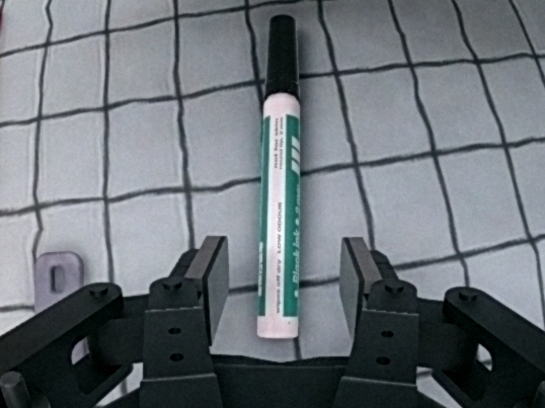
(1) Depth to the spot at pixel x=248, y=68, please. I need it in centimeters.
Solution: That's 21 cm.
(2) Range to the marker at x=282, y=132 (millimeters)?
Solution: The camera is 189 mm from the marker at x=282, y=132.
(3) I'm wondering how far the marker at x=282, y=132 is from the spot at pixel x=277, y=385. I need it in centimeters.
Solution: 13 cm
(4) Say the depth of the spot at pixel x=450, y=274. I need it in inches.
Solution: About 7 in from the camera.
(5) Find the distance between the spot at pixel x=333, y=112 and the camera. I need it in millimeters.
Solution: Close to 207 mm.
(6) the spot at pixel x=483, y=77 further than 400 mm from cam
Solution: no
